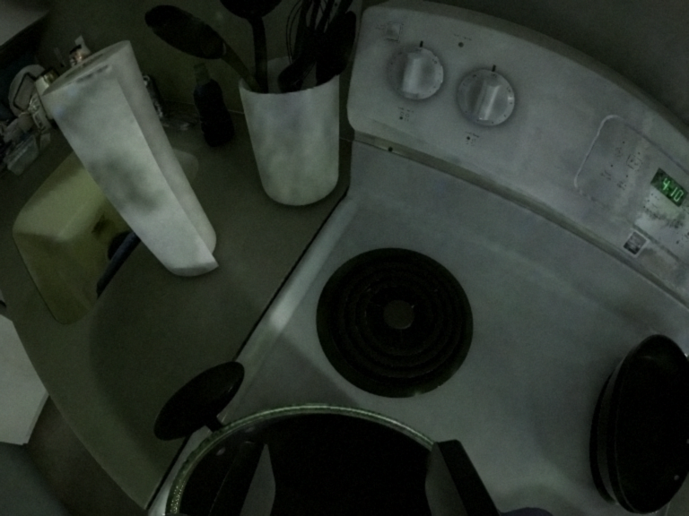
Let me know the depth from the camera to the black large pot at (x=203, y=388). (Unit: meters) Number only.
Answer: 0.190
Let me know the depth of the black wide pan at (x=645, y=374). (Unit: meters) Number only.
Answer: 0.269
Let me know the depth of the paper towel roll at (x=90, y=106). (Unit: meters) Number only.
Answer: 0.141
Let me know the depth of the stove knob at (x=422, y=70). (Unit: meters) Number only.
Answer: 0.236
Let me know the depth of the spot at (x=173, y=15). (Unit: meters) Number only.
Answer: 0.209
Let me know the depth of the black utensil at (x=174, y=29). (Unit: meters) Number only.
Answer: 0.218
